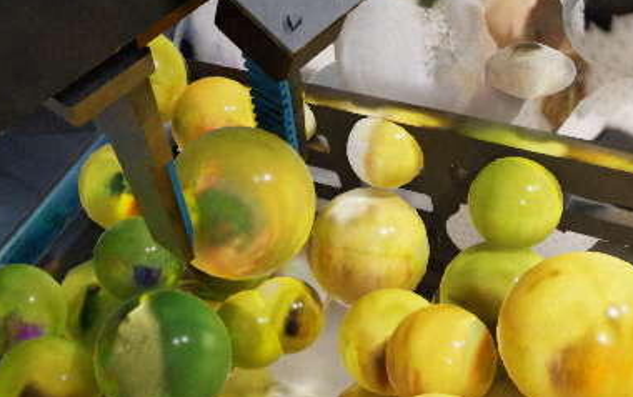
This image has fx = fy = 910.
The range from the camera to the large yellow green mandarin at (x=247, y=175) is 11.2 inches.
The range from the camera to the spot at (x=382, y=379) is 14.8 inches.
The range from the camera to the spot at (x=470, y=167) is 15.7 inches.
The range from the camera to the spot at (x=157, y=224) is 11.2 inches.
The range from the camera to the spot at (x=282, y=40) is 8.0 inches.
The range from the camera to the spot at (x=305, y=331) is 16.5 inches.
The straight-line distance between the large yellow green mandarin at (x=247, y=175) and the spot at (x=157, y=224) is 1.3 inches.
